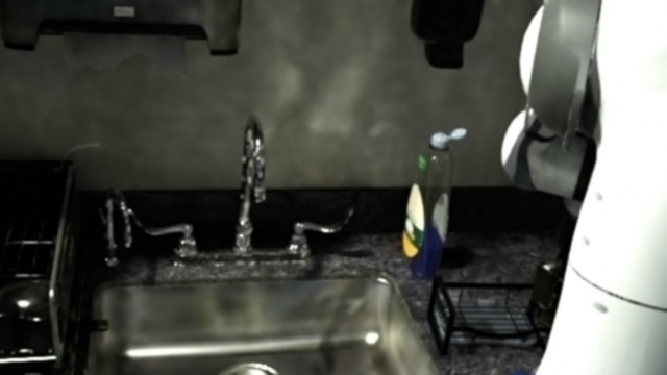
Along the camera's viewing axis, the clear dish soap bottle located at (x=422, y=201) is 1.41 m out.
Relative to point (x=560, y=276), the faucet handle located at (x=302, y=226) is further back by 0.40 m.
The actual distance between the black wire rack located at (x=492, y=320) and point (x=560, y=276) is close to 0.33 m.
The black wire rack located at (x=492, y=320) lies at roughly 1.37 m from the camera.
